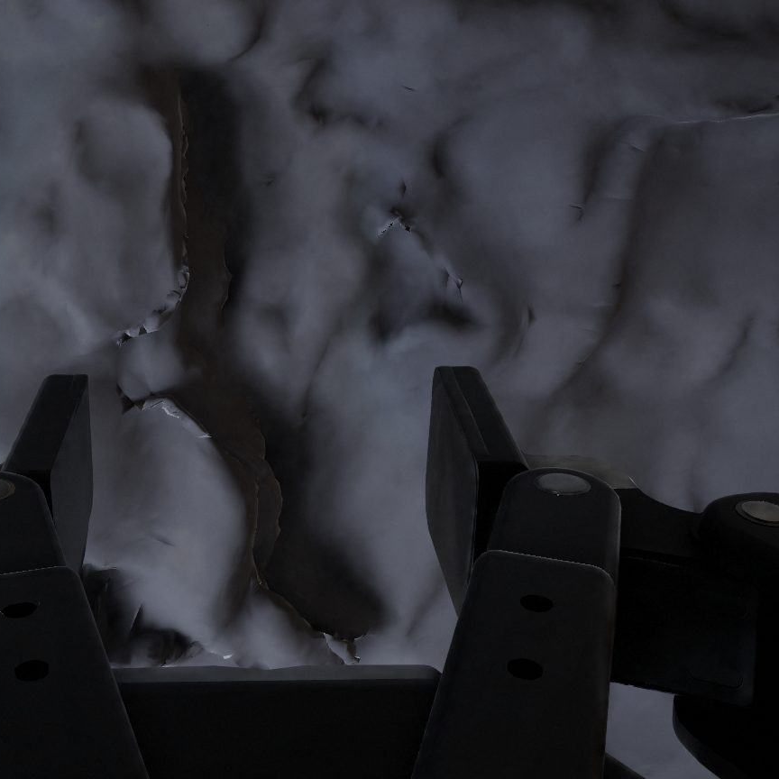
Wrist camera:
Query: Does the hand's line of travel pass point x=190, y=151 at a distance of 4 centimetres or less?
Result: yes
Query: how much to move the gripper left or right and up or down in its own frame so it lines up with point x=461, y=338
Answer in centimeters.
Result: right: 5.4; down: 2.5
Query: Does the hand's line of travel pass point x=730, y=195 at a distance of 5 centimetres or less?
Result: no
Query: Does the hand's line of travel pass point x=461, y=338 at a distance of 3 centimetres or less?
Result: no
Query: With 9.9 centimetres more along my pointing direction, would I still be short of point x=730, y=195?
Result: yes
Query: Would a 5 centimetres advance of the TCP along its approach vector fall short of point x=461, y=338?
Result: yes
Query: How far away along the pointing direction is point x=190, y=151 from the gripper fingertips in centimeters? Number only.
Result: 11.6
